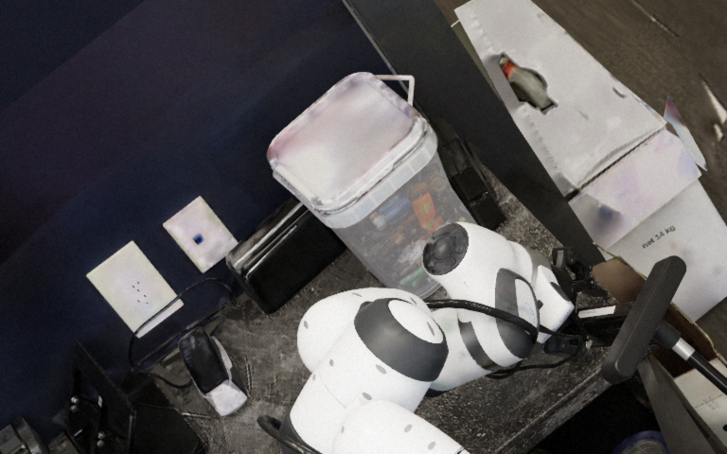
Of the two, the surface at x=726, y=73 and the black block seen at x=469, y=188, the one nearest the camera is the black block seen at x=469, y=188.
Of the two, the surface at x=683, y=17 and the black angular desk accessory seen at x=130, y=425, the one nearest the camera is the black angular desk accessory seen at x=130, y=425.
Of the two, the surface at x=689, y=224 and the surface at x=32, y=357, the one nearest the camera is the surface at x=32, y=357.
